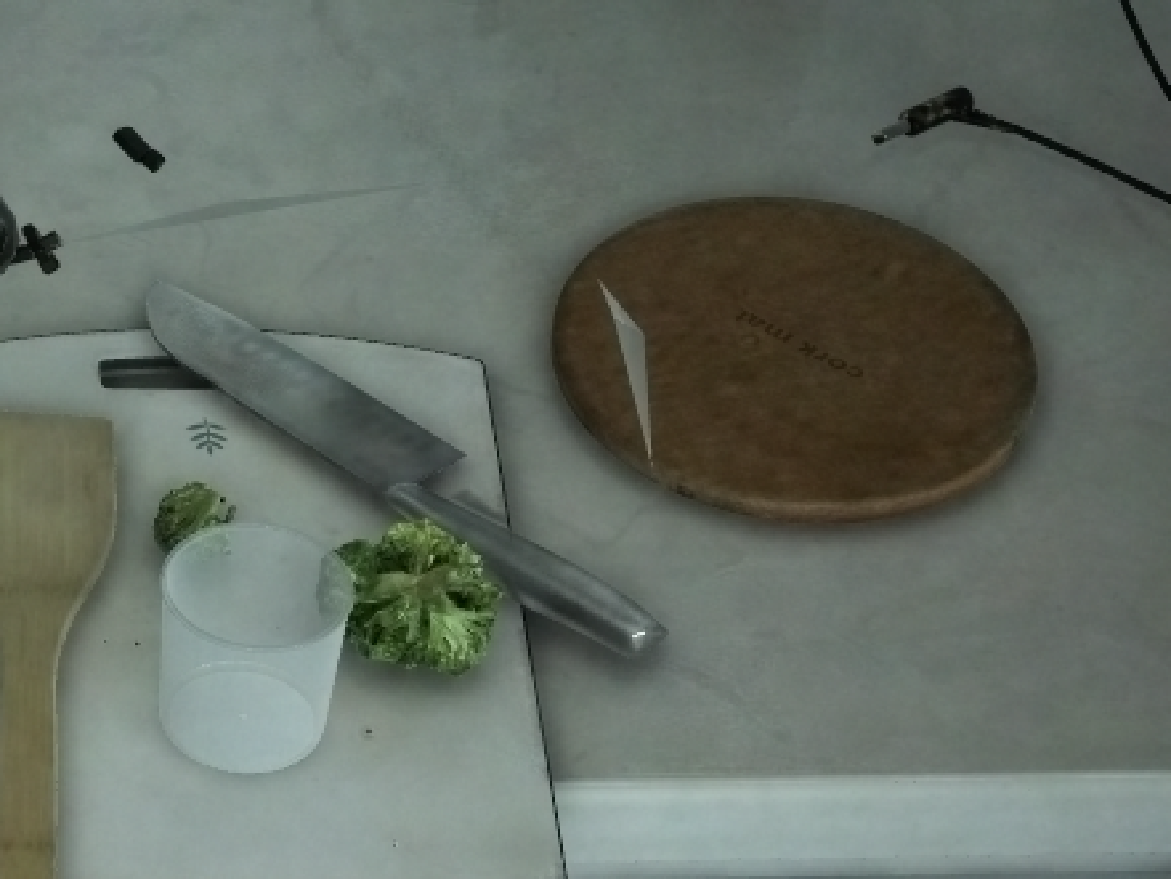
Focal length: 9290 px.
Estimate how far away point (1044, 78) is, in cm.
364.1
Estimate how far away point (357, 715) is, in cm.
333.1
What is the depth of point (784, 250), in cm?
353.7
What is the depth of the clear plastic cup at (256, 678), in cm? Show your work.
Actual size ≈ 9.0 cm
Endpoints: (256, 520), (256, 772)
Size in pixels = 772 - 520 = 252 px
Distance = focal length × actual size / size in pixels = 9290 × 9.0 / 252 = 331.8 cm
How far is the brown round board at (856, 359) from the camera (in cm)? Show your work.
Actual size ≈ 18.3 cm
Endpoints: (552, 359), (1035, 359)
Size in pixels = 1035 - 552 = 483 px
Distance = focal length × actual size / size in pixels = 9290 × 18.3 / 483 = 352.0 cm
